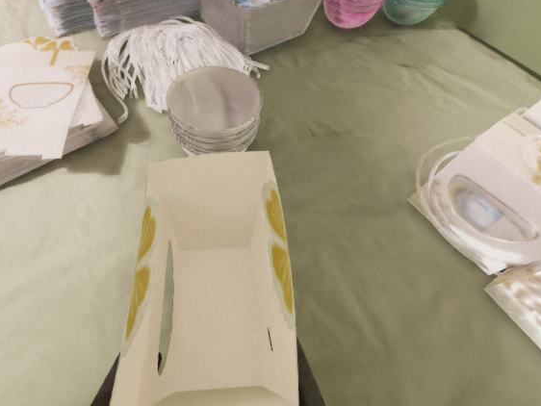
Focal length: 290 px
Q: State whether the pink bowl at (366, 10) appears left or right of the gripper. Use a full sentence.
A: To grasp the pink bowl at (366, 10), the jaws have to slide right.
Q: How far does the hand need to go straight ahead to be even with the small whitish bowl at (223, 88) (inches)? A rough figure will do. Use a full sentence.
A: To be level with the small whitish bowl at (223, 88), the gripper must still advance 7 in.
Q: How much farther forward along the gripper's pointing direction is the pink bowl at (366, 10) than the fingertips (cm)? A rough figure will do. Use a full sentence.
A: The gripper's remaining advance to be level with the pink bowl at (366, 10) is 31 cm.
